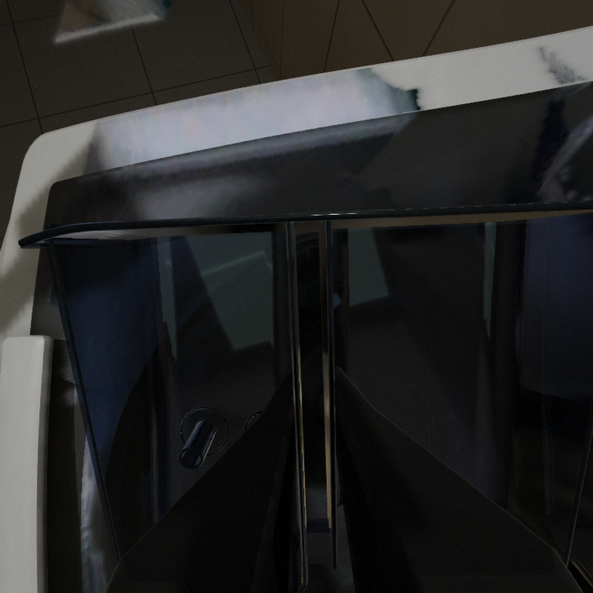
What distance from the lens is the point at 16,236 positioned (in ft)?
0.60

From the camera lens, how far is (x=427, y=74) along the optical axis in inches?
6.98

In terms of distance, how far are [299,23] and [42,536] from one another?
48.52 inches

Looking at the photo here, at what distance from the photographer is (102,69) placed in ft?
4.02

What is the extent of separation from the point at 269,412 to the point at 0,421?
172mm

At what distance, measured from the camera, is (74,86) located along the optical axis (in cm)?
120.4

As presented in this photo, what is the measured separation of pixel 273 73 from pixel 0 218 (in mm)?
1226

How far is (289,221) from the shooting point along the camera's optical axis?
8.2 cm

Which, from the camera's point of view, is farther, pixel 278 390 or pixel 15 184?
pixel 15 184

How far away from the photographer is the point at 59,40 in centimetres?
122.8

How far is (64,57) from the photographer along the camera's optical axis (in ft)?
4.00

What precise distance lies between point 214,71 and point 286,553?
1.62m

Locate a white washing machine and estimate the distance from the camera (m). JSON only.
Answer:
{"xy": [335, 98], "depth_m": 0.176}

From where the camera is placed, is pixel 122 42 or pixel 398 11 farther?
pixel 122 42

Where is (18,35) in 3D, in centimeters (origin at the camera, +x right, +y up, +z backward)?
(-114.8, 107.8, -121.5)

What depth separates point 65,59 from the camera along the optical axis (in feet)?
4.00

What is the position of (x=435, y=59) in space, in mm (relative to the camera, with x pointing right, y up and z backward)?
(85, 144, -179)

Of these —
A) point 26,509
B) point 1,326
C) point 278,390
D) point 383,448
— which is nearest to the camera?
point 383,448
